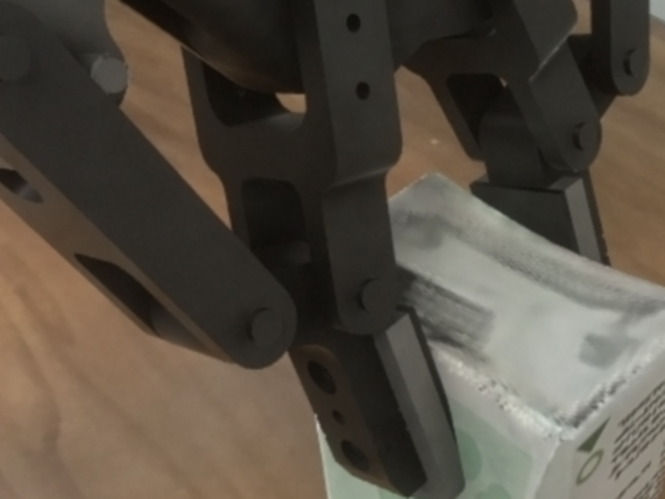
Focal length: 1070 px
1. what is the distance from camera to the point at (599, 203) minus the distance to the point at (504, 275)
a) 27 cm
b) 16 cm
a
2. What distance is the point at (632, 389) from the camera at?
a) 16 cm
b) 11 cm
a
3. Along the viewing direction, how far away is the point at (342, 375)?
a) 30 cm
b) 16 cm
b
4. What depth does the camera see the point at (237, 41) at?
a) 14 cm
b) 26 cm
a
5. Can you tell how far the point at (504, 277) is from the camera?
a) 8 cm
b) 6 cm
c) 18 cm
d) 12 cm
c
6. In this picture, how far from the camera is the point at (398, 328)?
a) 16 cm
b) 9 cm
a
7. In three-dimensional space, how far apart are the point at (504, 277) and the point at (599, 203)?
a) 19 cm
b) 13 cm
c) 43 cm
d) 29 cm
d
